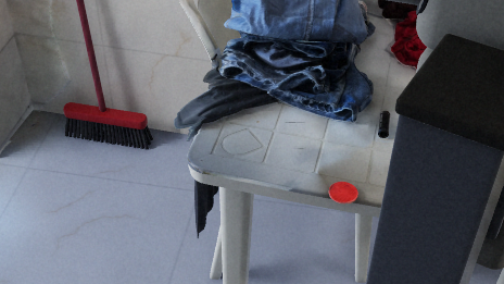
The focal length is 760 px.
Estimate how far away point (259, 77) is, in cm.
148.0
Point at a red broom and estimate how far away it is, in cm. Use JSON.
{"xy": [99, 115], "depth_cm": 241.9}
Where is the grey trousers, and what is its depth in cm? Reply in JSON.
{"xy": [218, 97], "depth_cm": 146.7}
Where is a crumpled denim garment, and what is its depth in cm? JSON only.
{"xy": [322, 87], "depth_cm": 145.2}
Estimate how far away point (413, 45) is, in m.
1.57
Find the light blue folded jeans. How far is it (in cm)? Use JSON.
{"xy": [292, 0], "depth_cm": 149.5}
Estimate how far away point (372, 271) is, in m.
0.89
